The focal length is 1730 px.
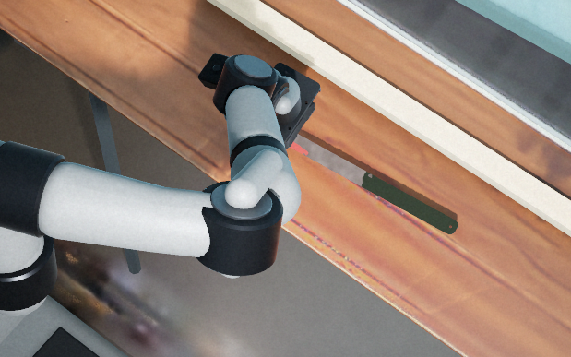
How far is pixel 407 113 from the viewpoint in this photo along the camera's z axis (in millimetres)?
2281

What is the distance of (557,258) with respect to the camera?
221.6 cm

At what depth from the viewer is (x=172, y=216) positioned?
5.671 feet

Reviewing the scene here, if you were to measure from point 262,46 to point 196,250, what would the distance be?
669 millimetres

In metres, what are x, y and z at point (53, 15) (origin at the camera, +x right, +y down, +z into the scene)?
(-0.323, -0.227, 2.401)

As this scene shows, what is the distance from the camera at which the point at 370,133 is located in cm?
230.0

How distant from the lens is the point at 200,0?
2.392 m

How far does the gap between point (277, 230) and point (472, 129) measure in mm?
615

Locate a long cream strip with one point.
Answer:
[367, 84]

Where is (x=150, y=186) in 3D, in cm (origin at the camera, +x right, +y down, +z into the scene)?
(-13.6, 0.8, 174.8)

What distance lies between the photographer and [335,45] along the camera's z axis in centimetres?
235.1

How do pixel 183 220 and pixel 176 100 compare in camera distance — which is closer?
pixel 183 220

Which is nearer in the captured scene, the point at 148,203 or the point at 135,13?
the point at 148,203

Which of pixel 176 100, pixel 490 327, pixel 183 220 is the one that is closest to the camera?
pixel 183 220

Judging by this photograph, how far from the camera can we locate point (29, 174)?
1732mm

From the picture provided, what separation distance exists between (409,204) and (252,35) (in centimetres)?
34.5

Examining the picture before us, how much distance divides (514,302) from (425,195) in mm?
184

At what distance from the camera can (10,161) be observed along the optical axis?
1740mm
